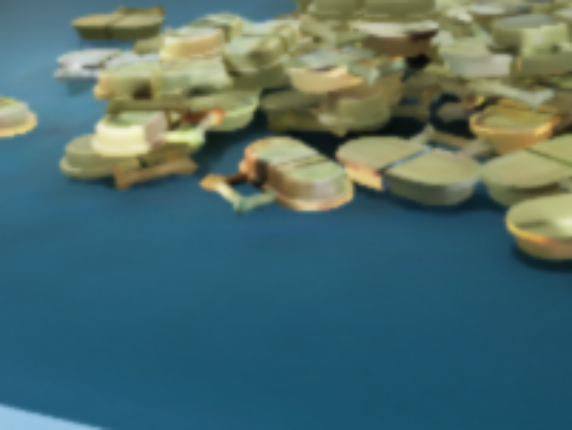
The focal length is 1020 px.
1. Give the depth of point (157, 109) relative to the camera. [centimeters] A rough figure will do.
14 cm.
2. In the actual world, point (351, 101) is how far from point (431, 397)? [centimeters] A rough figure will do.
6 cm.
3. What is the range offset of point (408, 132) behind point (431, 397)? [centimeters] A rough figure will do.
6 cm.
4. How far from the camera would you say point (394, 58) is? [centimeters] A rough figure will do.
14 cm.
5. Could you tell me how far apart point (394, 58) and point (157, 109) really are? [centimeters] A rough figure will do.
3 cm.
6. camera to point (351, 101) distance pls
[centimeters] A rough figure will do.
14 cm.
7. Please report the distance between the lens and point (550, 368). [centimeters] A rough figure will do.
9 cm.
